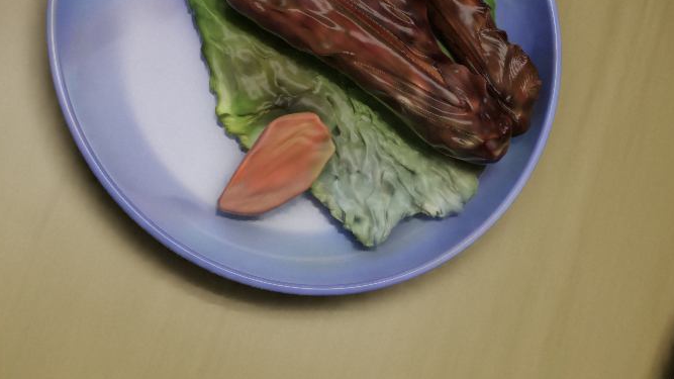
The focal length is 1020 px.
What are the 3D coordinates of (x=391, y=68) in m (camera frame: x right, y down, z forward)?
(0.022, -0.049, 0.410)

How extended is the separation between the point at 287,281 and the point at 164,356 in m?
0.061

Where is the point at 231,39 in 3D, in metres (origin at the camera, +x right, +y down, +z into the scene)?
(-0.044, -0.062, 0.421)

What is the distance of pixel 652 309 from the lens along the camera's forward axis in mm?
469

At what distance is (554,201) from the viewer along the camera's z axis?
463 millimetres

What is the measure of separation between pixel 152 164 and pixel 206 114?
3.1cm

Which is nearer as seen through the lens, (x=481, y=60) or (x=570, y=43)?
(x=481, y=60)

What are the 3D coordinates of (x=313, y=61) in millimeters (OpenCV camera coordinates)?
(-10, -54, 432)

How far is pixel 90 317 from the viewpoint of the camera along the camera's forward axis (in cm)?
40.7

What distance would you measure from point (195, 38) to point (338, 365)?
5.90 inches

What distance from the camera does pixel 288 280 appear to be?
407 millimetres

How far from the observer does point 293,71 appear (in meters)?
0.424

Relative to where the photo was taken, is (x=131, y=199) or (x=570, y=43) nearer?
(x=131, y=199)

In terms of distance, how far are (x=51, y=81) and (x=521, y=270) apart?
0.219 metres

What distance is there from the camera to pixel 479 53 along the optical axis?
429 millimetres

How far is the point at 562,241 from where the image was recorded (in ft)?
1.514

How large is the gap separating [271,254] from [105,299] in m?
0.070

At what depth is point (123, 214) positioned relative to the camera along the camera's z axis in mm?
415

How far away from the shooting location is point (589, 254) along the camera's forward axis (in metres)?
0.464

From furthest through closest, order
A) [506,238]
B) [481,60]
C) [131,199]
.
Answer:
[506,238] > [481,60] > [131,199]

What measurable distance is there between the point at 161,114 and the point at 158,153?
16 millimetres

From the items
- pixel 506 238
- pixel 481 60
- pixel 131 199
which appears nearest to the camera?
pixel 131 199

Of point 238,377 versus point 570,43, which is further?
point 570,43
